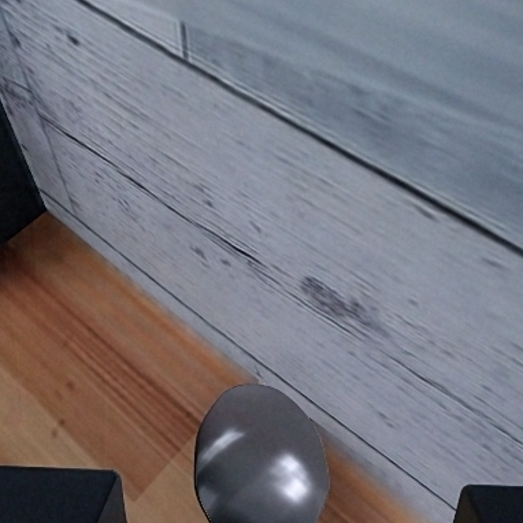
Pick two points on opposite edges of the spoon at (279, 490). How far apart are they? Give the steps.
Physical size ≈ 3.1 cm
Opposite edges: (194, 490), (328, 490)
Size in pixels = 328 - 194 = 134 px
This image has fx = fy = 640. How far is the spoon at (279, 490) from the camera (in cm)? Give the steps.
Distance = focal length · physical size / size in pixels = 640 · 3.1 / 134 = 14.8 cm
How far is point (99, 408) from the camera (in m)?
0.200
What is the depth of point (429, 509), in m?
0.183
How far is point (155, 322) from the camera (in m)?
0.219
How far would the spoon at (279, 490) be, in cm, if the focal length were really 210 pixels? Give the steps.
Distance = focal length · physical size / size in pixels = 210 · 3.1 / 134 = 4.9 cm
